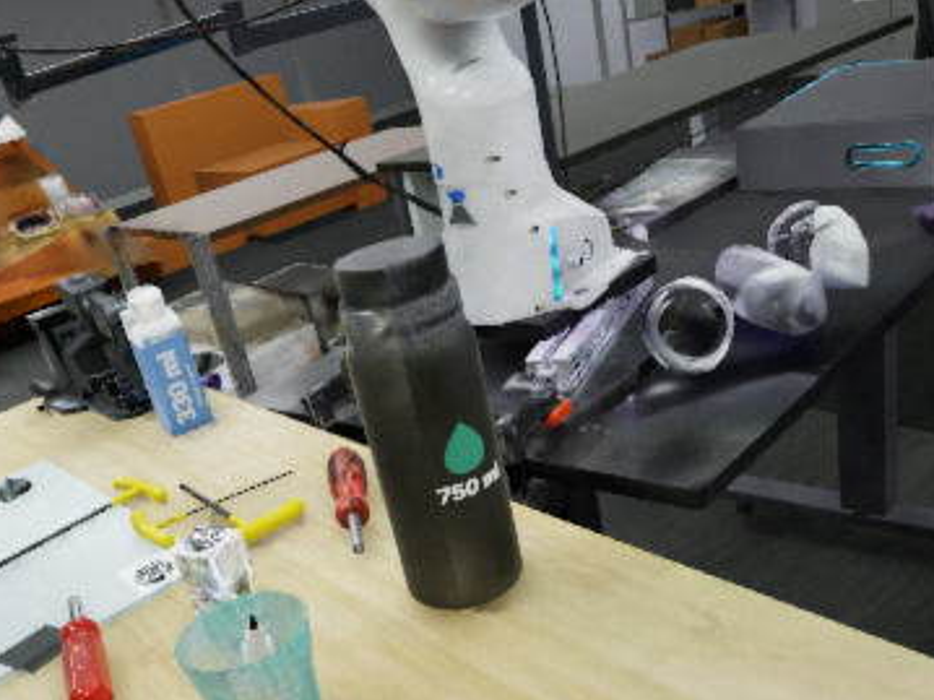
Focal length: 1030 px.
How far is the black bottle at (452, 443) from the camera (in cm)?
65.9
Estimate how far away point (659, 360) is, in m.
0.98
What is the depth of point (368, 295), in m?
0.60
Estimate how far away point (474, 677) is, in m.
0.62
